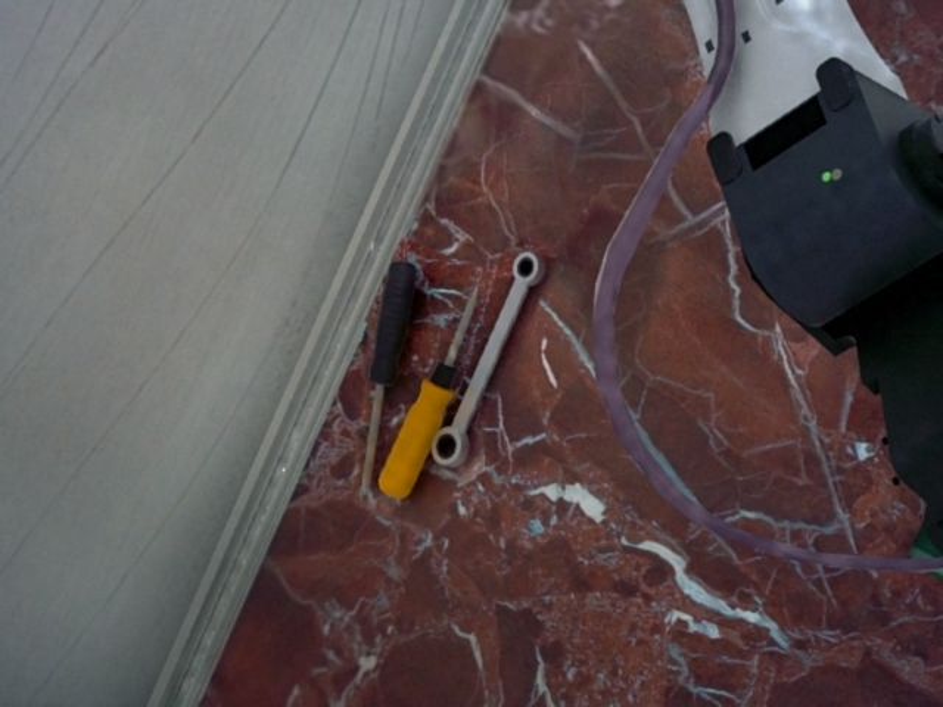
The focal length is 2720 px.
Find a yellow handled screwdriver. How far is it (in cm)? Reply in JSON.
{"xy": [423, 410], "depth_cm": 165.3}
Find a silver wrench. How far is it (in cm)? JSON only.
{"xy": [456, 433], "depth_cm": 164.8}
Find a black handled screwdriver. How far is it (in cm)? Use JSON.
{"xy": [389, 324], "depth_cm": 167.9}
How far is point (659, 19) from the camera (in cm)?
161.0
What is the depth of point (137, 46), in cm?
158.7
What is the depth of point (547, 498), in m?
1.61
